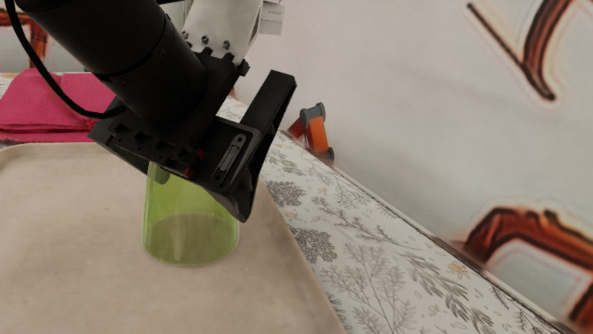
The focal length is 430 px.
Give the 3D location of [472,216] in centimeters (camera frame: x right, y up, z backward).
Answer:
(17.6, -5.0, -42.9)

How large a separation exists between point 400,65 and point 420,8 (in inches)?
2.45

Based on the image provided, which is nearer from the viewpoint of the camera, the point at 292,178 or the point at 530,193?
the point at 530,193

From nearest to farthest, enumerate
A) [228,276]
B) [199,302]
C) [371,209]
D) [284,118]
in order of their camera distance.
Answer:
1. [199,302]
2. [228,276]
3. [371,209]
4. [284,118]

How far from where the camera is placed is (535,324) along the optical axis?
340 millimetres

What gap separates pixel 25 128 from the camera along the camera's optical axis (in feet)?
1.670

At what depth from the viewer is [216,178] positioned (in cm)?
28.2

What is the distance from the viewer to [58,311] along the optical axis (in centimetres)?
28.7

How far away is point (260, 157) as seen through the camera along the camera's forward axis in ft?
1.079

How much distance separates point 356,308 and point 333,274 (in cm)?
4.2

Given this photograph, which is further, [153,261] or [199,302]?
[153,261]

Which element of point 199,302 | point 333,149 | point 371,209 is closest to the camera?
point 199,302

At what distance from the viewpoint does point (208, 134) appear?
30.0 centimetres

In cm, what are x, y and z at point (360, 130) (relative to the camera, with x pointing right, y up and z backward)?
(8.3, 4.7, -55.0)

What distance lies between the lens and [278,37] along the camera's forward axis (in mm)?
684

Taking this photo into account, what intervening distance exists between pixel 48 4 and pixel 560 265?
1.347 feet

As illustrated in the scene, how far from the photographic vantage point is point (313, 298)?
1.064ft

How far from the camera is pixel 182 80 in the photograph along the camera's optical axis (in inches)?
10.57

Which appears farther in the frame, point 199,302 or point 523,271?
point 523,271

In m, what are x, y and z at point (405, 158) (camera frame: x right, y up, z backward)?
(0.126, 0.010, -0.492)

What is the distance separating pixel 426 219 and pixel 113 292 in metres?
0.328

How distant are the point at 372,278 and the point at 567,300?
16.5cm

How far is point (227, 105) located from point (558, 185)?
1.726ft
